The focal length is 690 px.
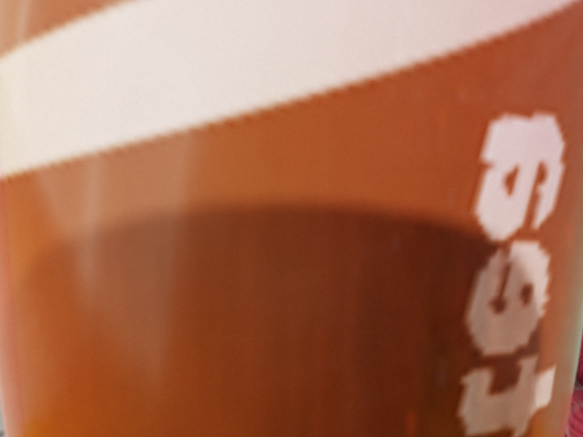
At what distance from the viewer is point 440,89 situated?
41mm

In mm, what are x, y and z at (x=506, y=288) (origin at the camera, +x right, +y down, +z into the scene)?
(15, 5, 47)

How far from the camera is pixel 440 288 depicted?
0.145 ft

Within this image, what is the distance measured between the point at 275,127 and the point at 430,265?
0.01 m

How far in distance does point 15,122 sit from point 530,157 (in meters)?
0.03

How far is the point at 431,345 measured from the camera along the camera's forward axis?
45 millimetres

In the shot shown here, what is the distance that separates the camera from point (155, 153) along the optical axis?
0.04 m

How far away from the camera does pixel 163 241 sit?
4.3 cm

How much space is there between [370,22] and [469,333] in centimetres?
2.1

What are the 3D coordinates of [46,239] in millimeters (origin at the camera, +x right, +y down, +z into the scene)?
(-17, 1, 47)

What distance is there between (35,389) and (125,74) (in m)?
0.03

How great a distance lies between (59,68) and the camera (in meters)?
0.04

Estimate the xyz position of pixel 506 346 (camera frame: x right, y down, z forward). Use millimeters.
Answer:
(15, 9, 48)

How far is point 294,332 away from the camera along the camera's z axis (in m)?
0.04

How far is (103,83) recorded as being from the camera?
0.136 feet

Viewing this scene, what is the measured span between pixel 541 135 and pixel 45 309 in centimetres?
3.6

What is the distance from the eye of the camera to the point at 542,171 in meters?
0.05
